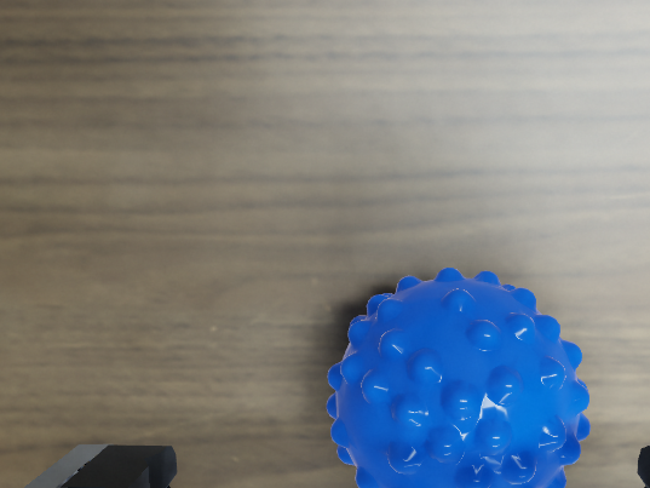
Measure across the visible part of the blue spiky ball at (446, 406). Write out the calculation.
True size: about 5.3 cm
Endpoints: (354, 464), (559, 336)
Size in the image = sqrt((559 - 354)^2 + (464 - 336)^2) = 242 px
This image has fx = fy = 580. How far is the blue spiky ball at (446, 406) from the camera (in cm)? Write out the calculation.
Distance from the camera = focal length * true size / size in the image = 580 * 5.3 / 242 = 12.7 cm
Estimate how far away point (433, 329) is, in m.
0.122
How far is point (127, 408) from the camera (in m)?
0.169
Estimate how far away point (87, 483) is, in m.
0.080
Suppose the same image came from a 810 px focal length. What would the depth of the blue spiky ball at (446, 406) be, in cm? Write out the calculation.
Distance from the camera = focal length * true size / size in the image = 810 * 5.3 / 242 = 17.7 cm
